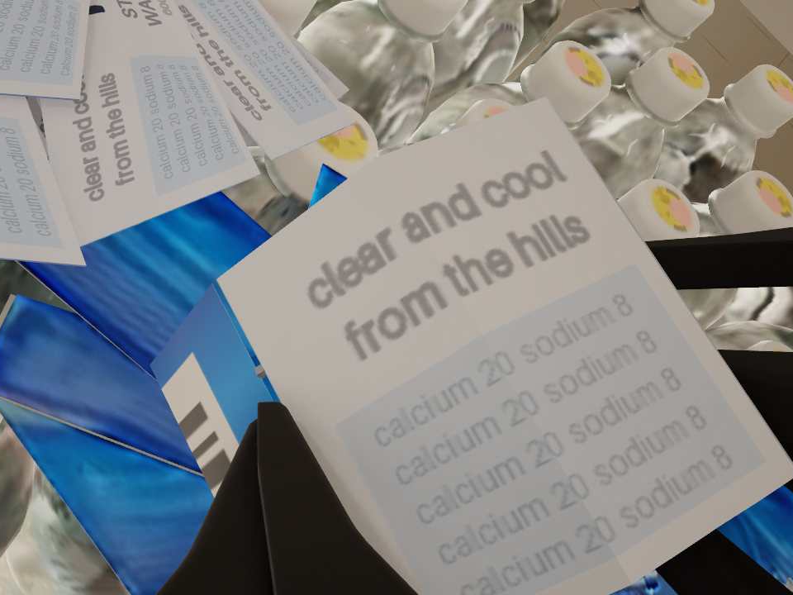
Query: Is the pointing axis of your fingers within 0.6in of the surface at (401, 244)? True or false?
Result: false
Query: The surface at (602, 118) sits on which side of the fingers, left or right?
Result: right
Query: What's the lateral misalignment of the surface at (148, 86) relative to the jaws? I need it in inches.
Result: 1.0 left
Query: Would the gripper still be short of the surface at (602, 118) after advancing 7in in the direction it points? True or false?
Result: true
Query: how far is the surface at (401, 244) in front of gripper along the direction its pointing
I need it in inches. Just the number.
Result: 0.3
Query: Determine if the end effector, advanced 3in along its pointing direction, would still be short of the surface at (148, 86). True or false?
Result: true
